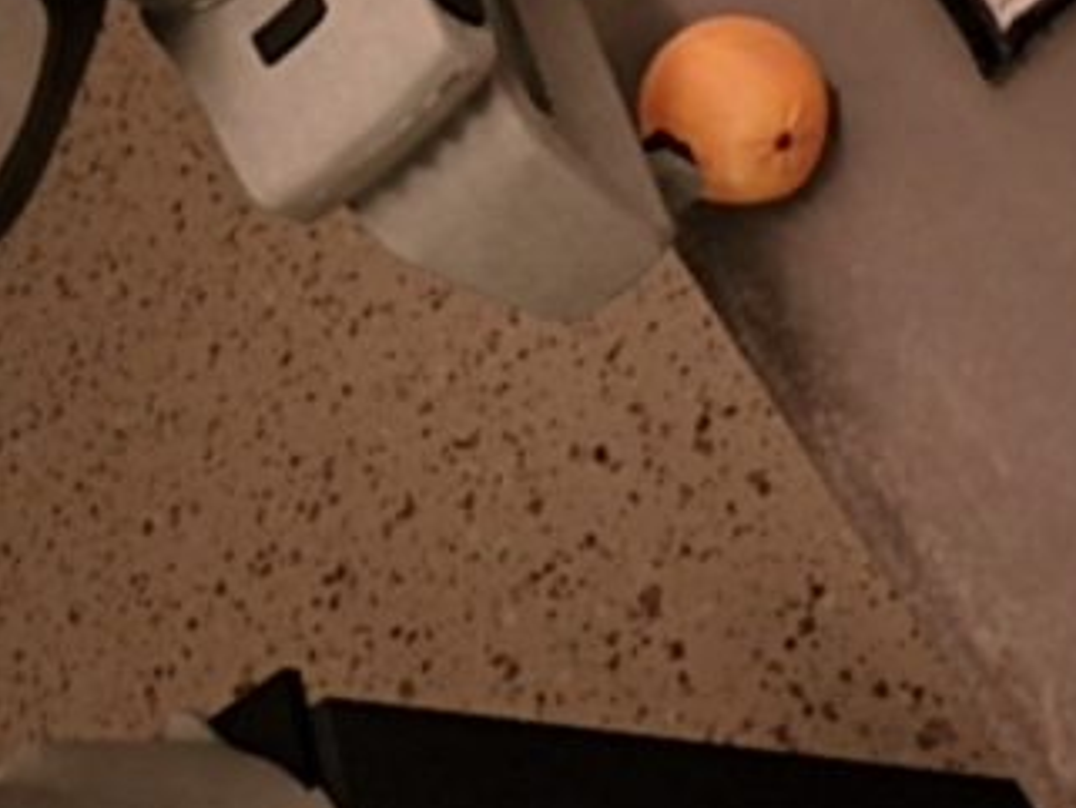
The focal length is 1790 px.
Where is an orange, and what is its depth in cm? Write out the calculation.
Location: (755, 82)
Edges: (674, 39), (804, 177)
Span in pixels = sqrt((804 - 674)**2 + (177 - 39)**2) = 190 px
True span ~ 5.8 cm
Distance from the camera = focal length * true span / span in pixels = 1790 * 5.8 / 190 = 54.6 cm
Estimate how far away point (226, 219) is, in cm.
221.7
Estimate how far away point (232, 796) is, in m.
0.618
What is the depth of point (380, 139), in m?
0.386
